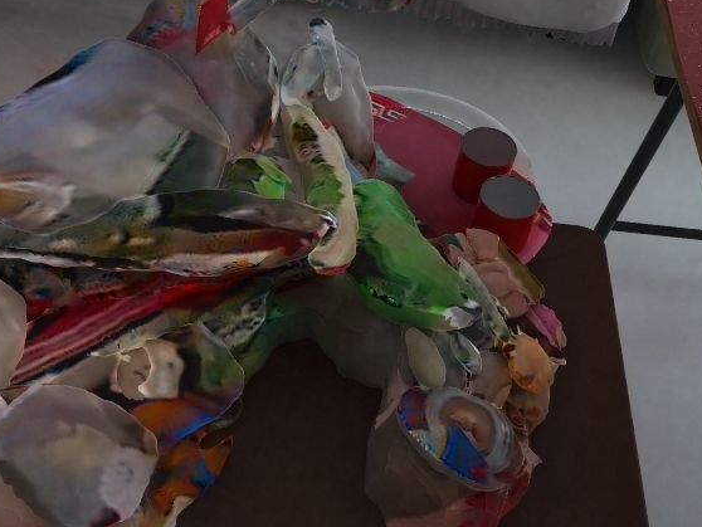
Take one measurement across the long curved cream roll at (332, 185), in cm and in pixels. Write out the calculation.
True size: about 4.8 cm
Edge pixels: (303, 191), (350, 182)
Size in pixels = sqrt((350 - 303)^2 + (191 - 182)^2) = 48 px
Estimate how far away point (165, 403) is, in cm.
77.5
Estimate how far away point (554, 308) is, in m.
0.973
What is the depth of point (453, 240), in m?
0.912
